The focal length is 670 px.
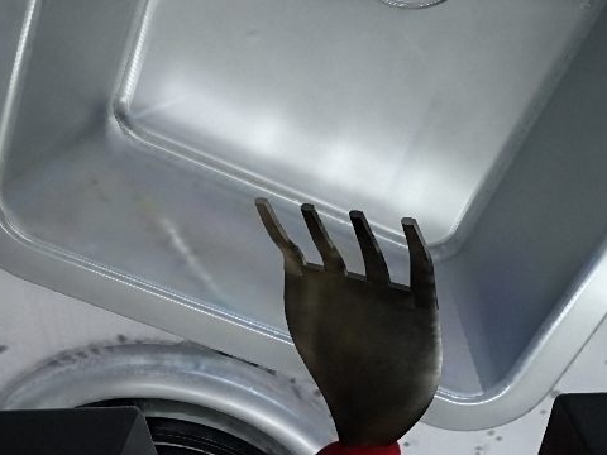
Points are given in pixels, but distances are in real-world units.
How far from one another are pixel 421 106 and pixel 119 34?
10.4 centimetres

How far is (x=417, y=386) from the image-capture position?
113 millimetres

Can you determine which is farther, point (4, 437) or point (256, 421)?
point (256, 421)

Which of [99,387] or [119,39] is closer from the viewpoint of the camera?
[99,387]

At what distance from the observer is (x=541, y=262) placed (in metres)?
0.20

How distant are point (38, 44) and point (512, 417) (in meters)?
0.17

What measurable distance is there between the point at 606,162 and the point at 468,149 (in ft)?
0.20

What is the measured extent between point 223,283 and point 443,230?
0.309ft

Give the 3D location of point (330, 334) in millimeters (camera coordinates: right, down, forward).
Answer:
(5, 18, 116)

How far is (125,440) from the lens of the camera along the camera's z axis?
4.9 centimetres

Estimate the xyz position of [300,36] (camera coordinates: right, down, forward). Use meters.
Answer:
(-0.001, -0.065, 0.227)

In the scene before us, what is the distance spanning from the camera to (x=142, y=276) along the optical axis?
19.3 cm

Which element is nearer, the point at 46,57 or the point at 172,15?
the point at 46,57

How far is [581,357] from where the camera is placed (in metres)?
0.20

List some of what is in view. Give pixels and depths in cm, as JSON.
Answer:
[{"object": "fork", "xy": [374, 351], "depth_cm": 11.4}]

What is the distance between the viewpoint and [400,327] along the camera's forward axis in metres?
0.11

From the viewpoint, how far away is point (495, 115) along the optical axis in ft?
0.77

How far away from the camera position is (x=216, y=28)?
22.7cm
